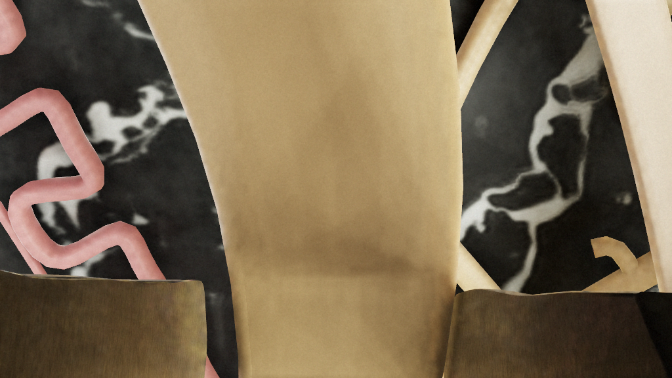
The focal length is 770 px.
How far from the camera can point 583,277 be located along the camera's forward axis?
23.1cm

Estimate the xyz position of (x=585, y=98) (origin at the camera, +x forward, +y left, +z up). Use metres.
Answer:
(0.203, -0.066, 0.024)

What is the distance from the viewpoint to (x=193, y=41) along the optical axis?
79mm

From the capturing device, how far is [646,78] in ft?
0.459

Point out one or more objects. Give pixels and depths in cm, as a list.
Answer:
- coral hanger (27, 233): 19.9 cm

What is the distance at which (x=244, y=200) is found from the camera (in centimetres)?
8.6

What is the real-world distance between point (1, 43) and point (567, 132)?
143mm

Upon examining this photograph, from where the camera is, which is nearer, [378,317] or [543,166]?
[378,317]

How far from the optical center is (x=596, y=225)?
22.2 centimetres

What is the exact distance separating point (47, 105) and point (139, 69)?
2.6 centimetres

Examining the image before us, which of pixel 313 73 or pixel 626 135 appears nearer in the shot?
pixel 313 73

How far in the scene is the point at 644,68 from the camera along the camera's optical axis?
0.139 meters

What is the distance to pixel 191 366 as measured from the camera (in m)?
0.090

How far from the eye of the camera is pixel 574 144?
0.210m

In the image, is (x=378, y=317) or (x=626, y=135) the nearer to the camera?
(x=378, y=317)

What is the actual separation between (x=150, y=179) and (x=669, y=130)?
133 millimetres

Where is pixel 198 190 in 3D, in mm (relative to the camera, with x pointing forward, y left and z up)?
(215, 38, 0)

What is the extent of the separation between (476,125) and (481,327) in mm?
132
